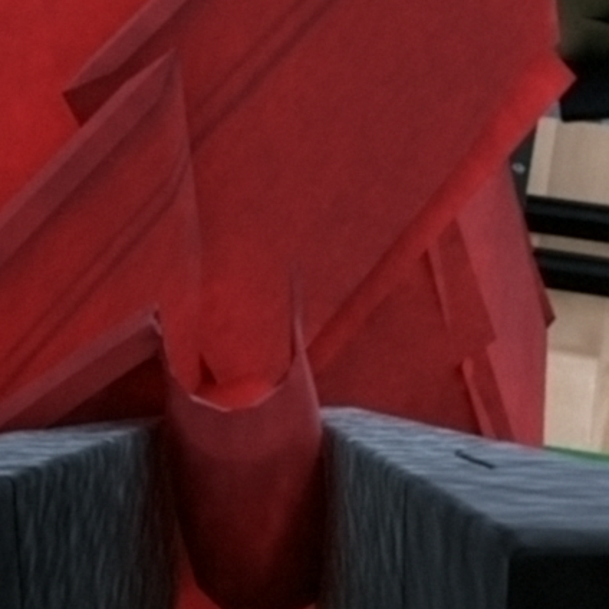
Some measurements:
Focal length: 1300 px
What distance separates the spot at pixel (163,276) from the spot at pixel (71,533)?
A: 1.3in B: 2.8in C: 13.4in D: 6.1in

B

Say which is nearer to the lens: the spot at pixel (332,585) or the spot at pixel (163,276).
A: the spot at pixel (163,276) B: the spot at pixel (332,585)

B

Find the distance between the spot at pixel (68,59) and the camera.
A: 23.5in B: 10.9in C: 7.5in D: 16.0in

C

